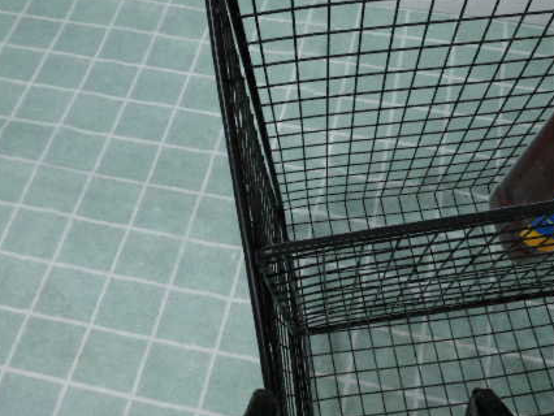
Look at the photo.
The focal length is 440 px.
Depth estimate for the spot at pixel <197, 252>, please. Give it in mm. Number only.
350
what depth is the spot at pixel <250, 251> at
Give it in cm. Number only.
13.7
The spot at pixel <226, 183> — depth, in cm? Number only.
37.2
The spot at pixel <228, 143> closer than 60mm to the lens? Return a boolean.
false
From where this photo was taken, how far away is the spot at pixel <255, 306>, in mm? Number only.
139
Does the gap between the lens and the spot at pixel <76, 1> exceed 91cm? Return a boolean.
false
